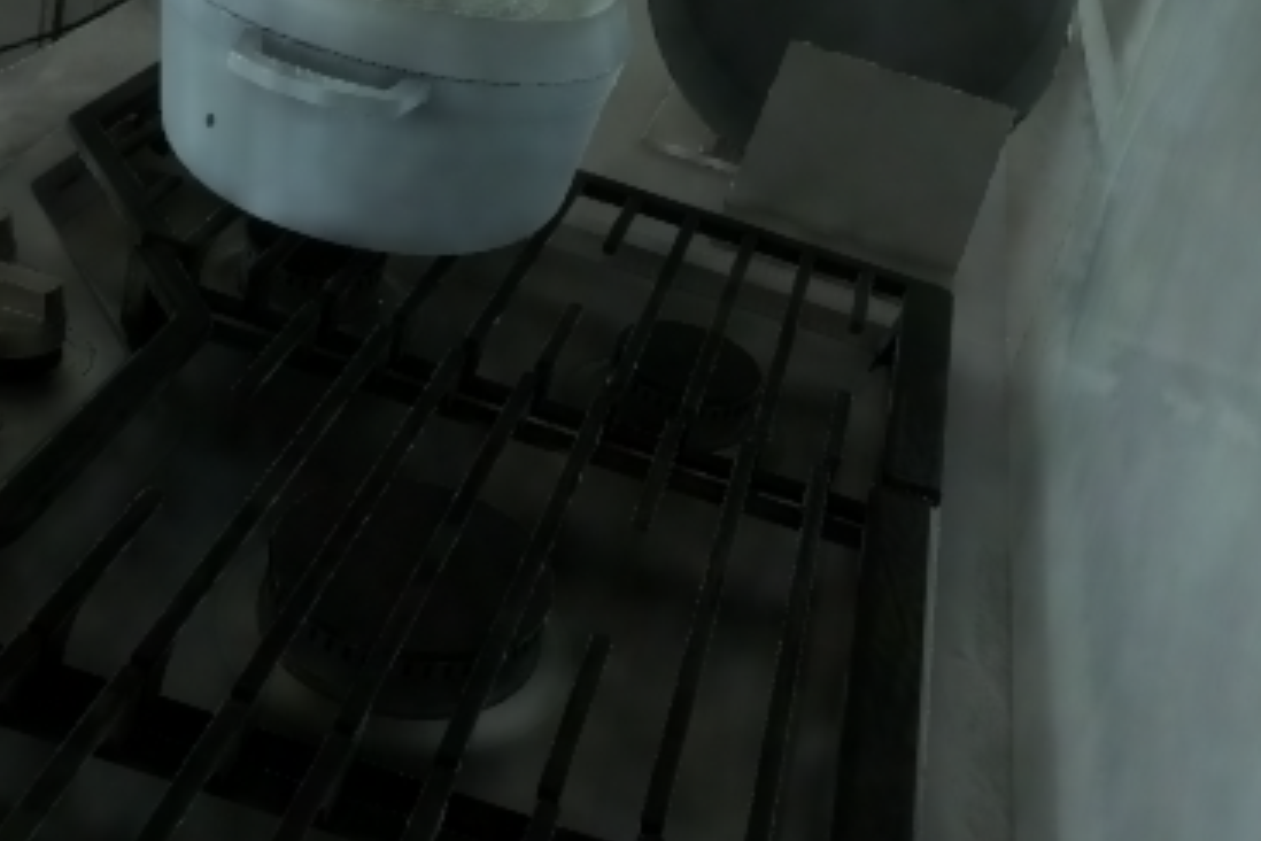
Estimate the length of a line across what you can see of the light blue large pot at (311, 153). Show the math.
True size ≈ 20.6 cm
Edges: (161, 79), (571, 177)
Size in pixels = √((571 - 161)² + (177 - 79)²) = 422 px
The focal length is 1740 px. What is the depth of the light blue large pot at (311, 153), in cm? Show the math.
Distance = focal length × true size / size in pixels = 1740 × 20.6 / 422 = 84.9 cm
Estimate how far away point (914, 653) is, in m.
0.689
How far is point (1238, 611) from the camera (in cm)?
50.5
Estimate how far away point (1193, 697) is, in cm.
52.0
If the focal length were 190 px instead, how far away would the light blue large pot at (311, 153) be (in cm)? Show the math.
Distance = focal length × true size / size in pixels = 190 × 20.6 / 422 = 9.3 cm
